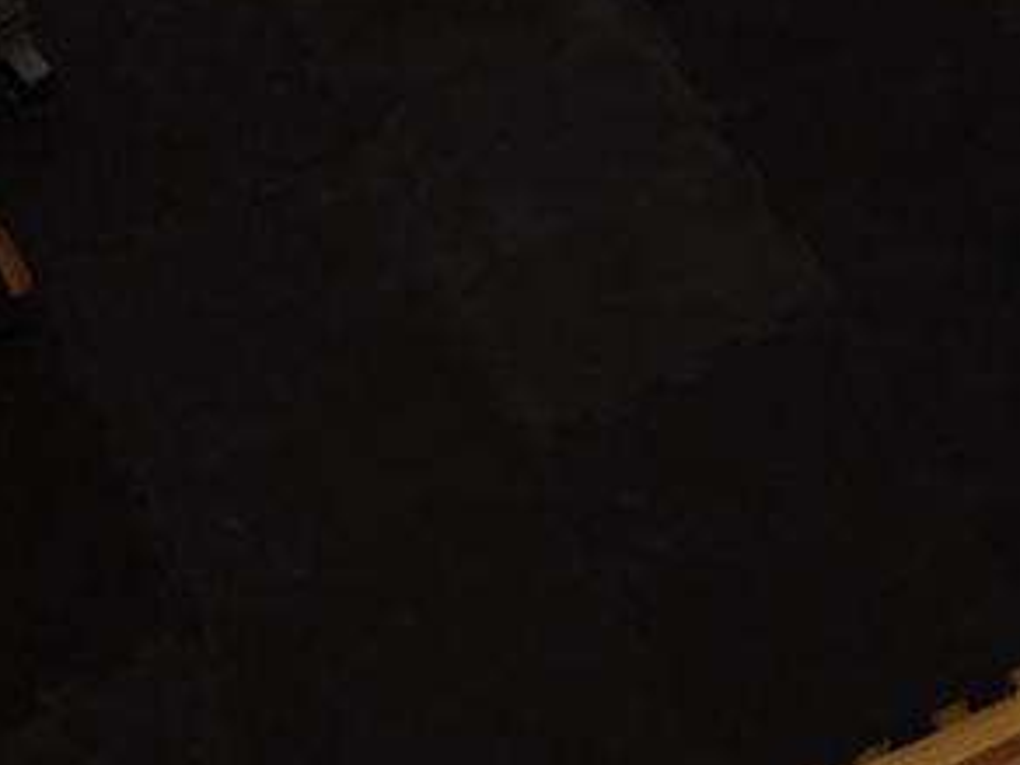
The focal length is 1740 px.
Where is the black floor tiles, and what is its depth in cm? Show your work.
Pixel: (225, 344)
Edges: (199, 213), (369, 541)
Apparent size = √((369 - 199)² + (541 - 213)²) = 369 px
Physical size ≈ 48.0 cm
Distance = focal length × physical size / apparent size = 1740 × 48.0 / 369 = 226.3 cm
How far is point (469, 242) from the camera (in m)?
2.32
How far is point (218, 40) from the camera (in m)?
2.40
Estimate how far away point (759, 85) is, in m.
2.45
